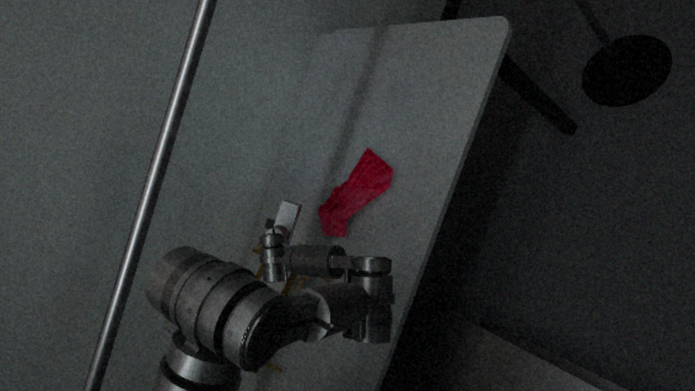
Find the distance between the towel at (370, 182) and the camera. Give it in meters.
1.30
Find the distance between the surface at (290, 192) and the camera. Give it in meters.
1.59
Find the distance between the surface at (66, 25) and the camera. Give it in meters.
1.11
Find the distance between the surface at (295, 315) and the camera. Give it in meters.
0.46
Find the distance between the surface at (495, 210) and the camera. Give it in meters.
1.81
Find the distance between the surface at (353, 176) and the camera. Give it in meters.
1.33
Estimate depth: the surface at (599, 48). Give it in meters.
1.68
